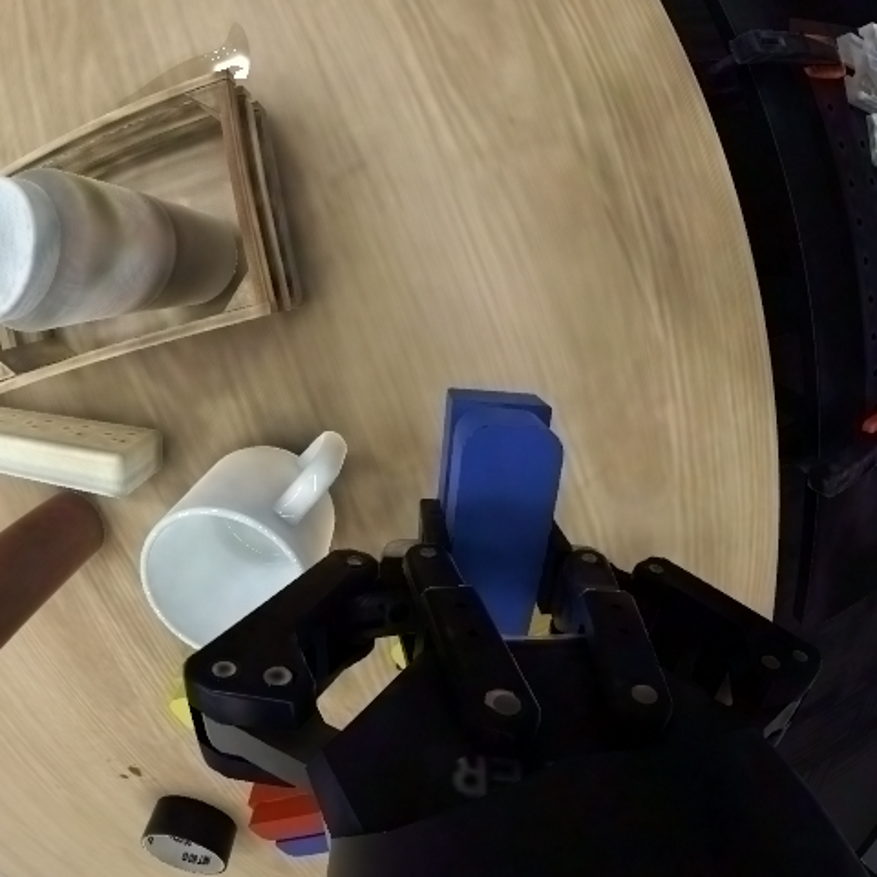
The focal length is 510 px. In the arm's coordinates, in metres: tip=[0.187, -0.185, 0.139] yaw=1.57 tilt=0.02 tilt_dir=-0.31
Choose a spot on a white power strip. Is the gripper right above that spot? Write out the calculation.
White power strip: at (117, 446)
Going straight down, the gripper lands at: (453, 439)
Gap right in the picture ≈ -0.172 m
Gap up in the picture ≈ -0.003 m
Picture right, in the arm's axes = (cos(yaw), sin(yaw)) = (cos(1.57), sin(1.57)) = (0.001, 1.000)
Picture up, in the arm's axes = (-sin(yaw), cos(yaw)) = (-1.000, 0.001)
Move = gap right × picture right + gap up × picture up = -0.172 × (0.001, 1.000) + (-0.003) × (-1.000, 0.001) = (0.003, -0.172) m
Goal = tip + move = (0.187, -0.185) + (0.003, -0.172) = (0.190, -0.357) m
Distance to move = √(0.003² + (-0.172)²) = 0.172 m
Lined up (within 0.02 m)? 0.172 ≥ 0.02, so no
